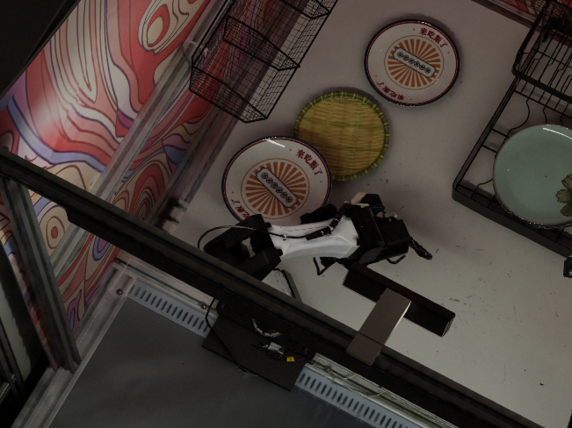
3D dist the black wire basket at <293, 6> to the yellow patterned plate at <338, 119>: 1 foot
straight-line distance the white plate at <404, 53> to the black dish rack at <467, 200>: 1 foot
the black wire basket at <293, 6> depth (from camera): 15 feet
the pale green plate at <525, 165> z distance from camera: 15 feet
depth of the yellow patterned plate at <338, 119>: 15 feet
